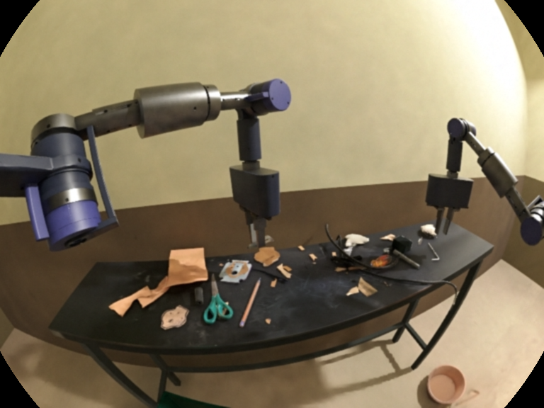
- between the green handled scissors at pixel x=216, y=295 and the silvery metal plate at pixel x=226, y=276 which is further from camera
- It's the silvery metal plate.
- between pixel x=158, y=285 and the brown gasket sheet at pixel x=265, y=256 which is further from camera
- It's the brown gasket sheet at pixel x=265, y=256.
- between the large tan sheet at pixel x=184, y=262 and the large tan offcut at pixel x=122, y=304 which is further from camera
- It's the large tan sheet.
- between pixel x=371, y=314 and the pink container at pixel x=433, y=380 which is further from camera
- It's the pink container at pixel x=433, y=380.
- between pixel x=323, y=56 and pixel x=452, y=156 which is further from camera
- It's pixel x=323, y=56.
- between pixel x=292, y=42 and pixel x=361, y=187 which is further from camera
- It's pixel x=361, y=187.
